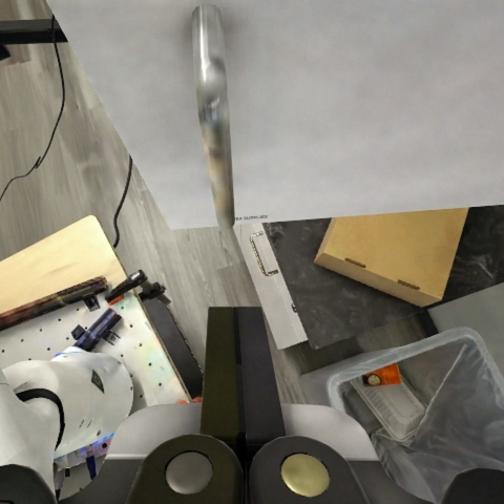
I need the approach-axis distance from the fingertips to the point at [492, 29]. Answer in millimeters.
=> 67
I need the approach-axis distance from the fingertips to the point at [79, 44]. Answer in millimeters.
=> 60
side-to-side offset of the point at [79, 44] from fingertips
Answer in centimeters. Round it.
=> 5 to the left
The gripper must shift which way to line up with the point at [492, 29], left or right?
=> right
